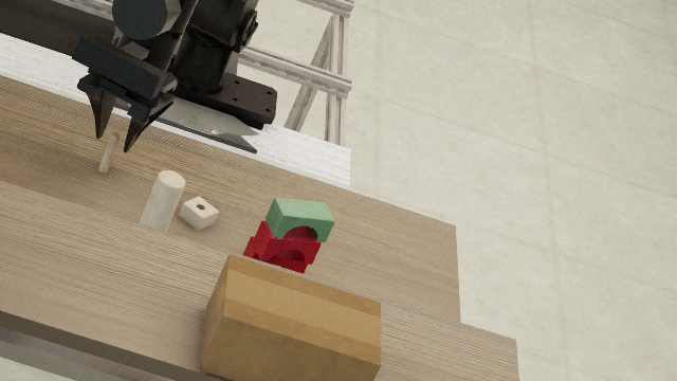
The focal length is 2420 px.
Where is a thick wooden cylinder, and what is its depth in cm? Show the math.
Position in the image: (170, 195)
Endpoints: (150, 195), (176, 205)
Size in the image = √((176 - 150)² + (205 - 195)²) = 28 px
True size ≈ 2.8 cm
Distance from the camera = focal length · true size / size in the image = 2420 · 2.8 / 28 = 242.0 cm
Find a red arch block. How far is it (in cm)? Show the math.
Position in the image: (307, 238)
Endpoints: (254, 239), (320, 247)
Size in the image = √((320 - 254)² + (247 - 239)²) = 66 px
True size ≈ 6.9 cm
Distance from the camera = focal length · true size / size in the image = 2420 · 6.9 / 66 = 253.0 cm
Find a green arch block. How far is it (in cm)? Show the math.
Position in the image: (304, 211)
Endpoints: (265, 216), (334, 223)
Size in the image = √((334 - 265)² + (223 - 216)²) = 69 px
True size ≈ 7.1 cm
Distance from the camera = focal length · true size / size in the image = 2420 · 7.1 / 69 = 249.0 cm
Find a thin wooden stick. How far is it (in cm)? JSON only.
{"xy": [110, 148], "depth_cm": 256.5}
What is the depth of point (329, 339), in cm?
213.4
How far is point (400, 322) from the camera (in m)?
2.317
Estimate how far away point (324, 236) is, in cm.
251.0
